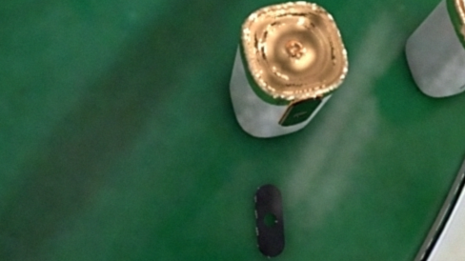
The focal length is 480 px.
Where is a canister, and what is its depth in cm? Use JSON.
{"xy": [301, 60], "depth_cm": 22.1}
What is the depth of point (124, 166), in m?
0.276
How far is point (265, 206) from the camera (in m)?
0.263
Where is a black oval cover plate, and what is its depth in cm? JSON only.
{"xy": [265, 205], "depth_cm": 26.4}
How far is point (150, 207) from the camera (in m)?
0.267
